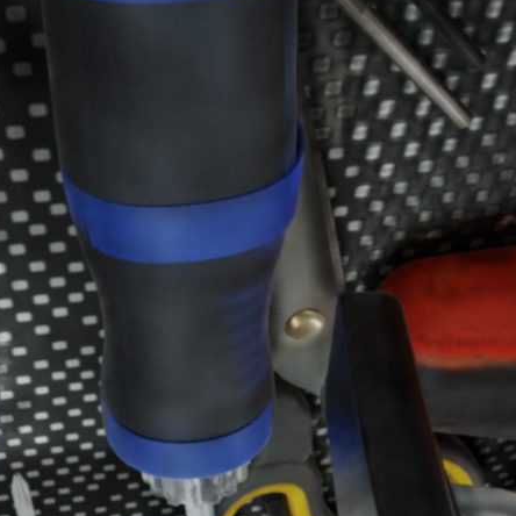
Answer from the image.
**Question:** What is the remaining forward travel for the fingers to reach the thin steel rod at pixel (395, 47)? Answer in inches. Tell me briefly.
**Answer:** 2.1 inches more.

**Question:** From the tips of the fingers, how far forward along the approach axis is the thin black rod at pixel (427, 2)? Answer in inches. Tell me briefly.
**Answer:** 2.1 inches from the fingertips.

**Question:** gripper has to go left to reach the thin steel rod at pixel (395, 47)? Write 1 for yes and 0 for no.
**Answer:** 0

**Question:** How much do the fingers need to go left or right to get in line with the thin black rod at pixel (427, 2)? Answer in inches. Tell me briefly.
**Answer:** 1.6 inches right, more or less.

